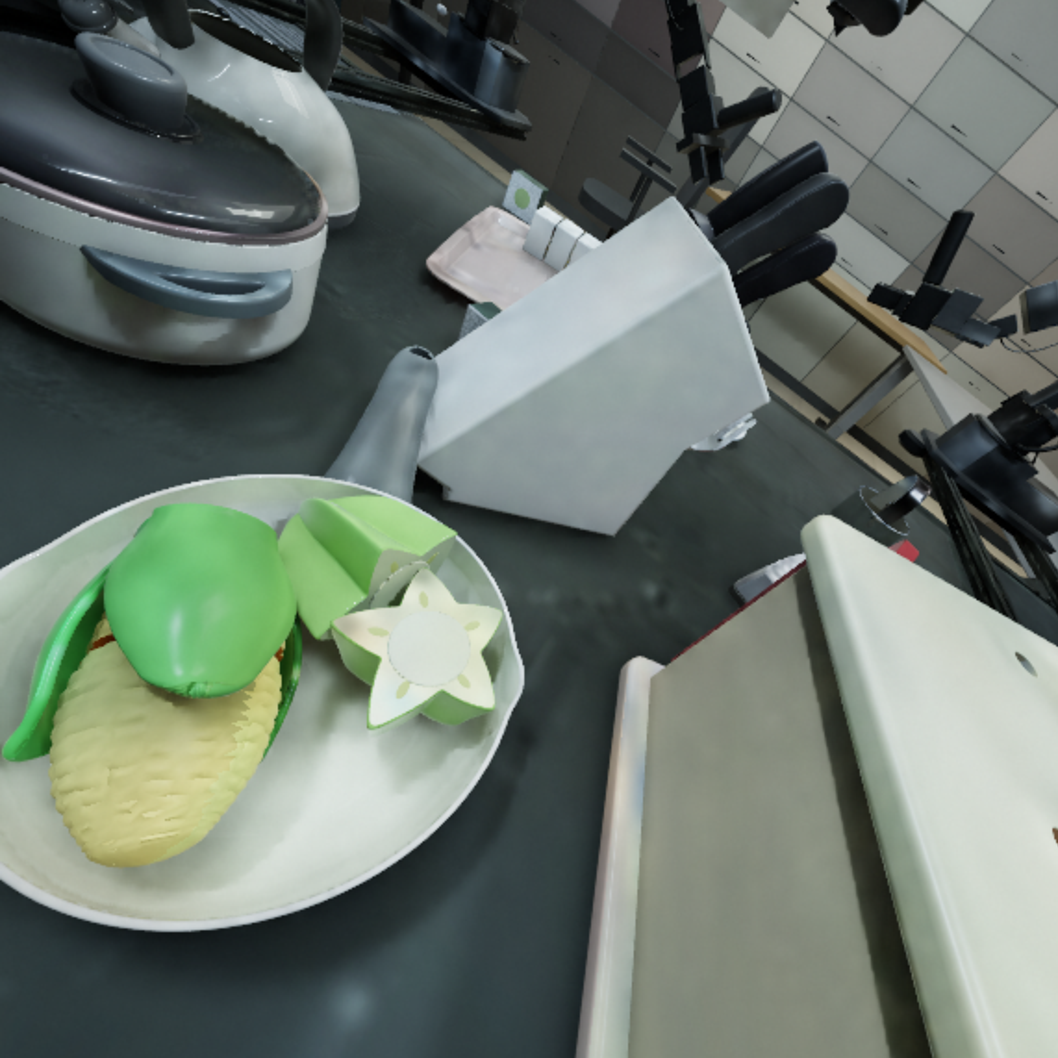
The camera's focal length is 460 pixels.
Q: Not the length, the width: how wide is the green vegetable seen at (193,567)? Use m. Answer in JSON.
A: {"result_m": 0.042}
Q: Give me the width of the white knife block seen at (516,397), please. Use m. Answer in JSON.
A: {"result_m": 0.142}
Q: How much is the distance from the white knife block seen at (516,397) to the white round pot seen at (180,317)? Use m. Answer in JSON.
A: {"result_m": 0.125}
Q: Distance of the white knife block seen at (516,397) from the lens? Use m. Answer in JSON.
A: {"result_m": 0.175}
